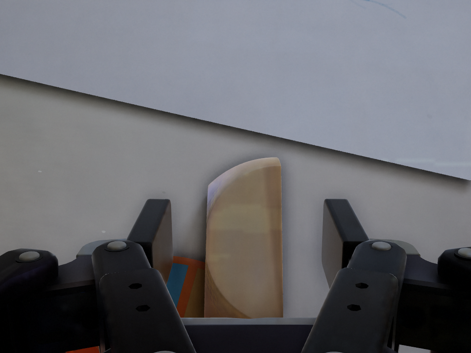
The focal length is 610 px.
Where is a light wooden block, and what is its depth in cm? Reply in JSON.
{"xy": [241, 242], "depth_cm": 19.0}
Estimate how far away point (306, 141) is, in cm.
22.5
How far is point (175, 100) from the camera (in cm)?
23.0
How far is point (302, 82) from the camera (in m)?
0.23
